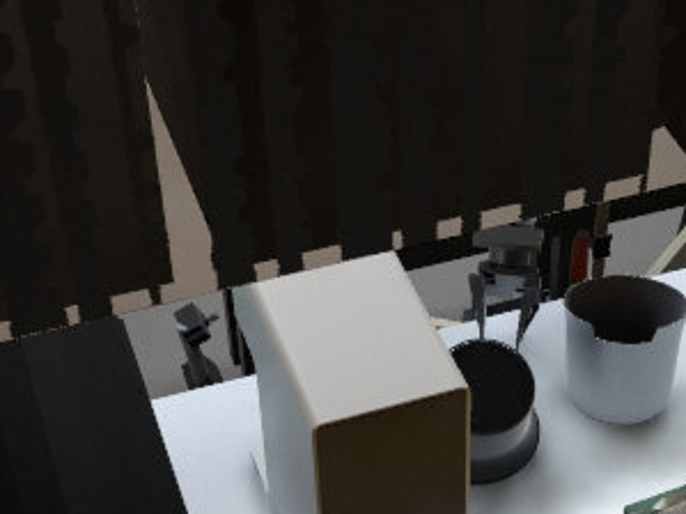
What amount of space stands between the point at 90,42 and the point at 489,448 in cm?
102.5

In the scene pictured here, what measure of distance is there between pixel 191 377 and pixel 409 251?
1.314 ft

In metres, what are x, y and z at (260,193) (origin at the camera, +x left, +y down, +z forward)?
(0.065, -0.050, 1.362)

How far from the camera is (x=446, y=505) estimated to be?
6.126 feet

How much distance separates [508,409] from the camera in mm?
2076

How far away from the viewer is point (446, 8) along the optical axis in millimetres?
1307

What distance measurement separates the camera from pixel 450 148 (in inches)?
54.84

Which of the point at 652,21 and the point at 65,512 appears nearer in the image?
the point at 652,21

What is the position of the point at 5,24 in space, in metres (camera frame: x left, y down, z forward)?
(0.234, -0.161, 1.203)

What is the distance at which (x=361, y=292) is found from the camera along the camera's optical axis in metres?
1.877

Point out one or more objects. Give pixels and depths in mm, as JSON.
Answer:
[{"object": "black coffee machine", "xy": [104, 487], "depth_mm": 1747}, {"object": "grey bin", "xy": [641, 359], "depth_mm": 2149}]

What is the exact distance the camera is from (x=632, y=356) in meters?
2.145

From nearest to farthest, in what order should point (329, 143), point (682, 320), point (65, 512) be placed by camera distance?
point (329, 143)
point (65, 512)
point (682, 320)

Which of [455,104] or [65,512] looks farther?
[65,512]

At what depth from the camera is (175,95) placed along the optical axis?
1450mm

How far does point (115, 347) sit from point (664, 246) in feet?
7.039

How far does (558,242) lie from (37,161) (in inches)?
87.67

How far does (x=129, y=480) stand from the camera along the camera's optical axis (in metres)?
1.759
